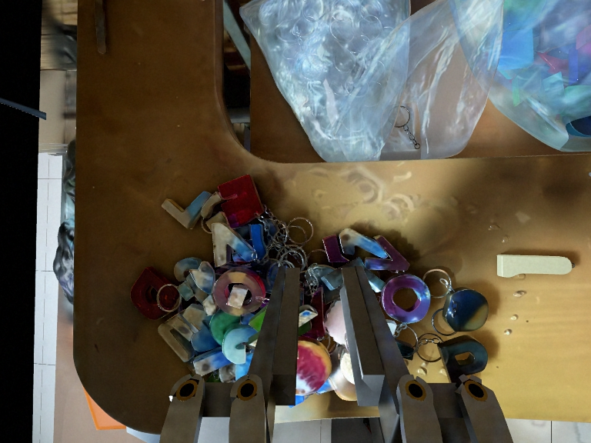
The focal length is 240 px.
[request] The point at x=233, y=354 to the point at x=314, y=376, how far (cm)? Answer in JSON.
[reply] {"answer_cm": 7.3}
[request] Would you say the point at x=181, y=411 or the point at x=243, y=295 is farther from the camera? Answer in JSON.
[reply] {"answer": "point at x=243, y=295"}
[request] I want to know how far the point at x=365, y=418 is from the camera. (Unit: cm) Answer in JSON.
[reply] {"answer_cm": 85.2}
[request] What is the Euclidean distance between the point at x=451, y=314 and the point at x=188, y=348 (cm)? Answer in JSON.
[reply] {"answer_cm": 23.7}
[request] Find the depth of the point at x=314, y=376. (Unit: cm) Answer in JSON.
[reply] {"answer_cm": 21.3}
[request] If you stretched a string from the point at x=243, y=295 straight to the point at x=365, y=418, how long would it be (cm)? Answer in JSON.
[reply] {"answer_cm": 95.6}
[request] Estimate depth: the point at x=233, y=354. (Unit: cm) Answer in JSON.
[reply] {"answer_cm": 20.6}
